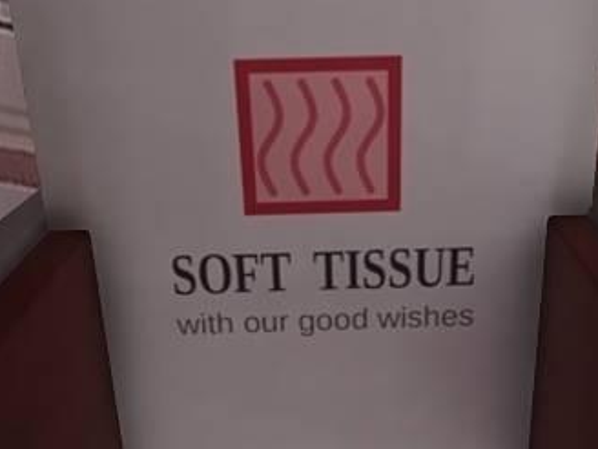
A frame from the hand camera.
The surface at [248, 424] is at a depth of 0.067 meters.
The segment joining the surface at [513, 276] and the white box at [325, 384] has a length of 0.017 meters.
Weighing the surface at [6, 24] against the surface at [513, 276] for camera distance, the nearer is the surface at [513, 276].
